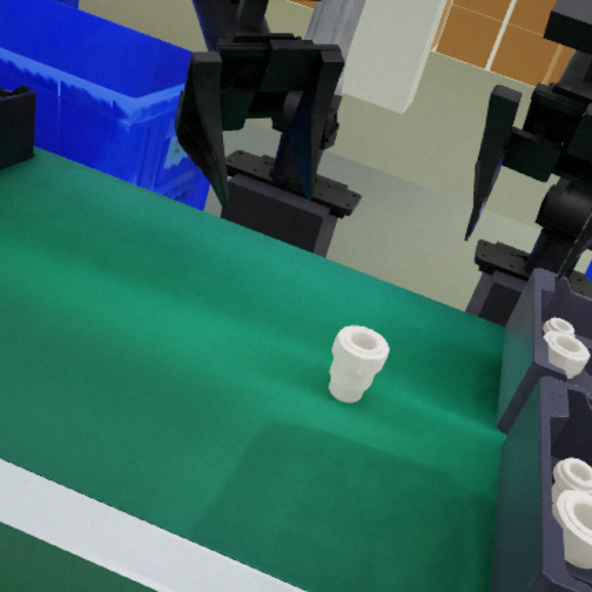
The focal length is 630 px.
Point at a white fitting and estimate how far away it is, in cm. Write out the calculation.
Pixel: (350, 384)
Edges: (336, 397), (370, 329)
Size in pixels = √((370 − 336)² + (397 − 329)²) = 76 px
Actual size ≈ 6.5 cm
Distance = focal length × actual size / size in pixels = 630 × 6.5 / 76 = 53.9 cm
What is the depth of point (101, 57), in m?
1.170
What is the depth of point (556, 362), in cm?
57.2
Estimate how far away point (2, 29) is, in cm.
117.3
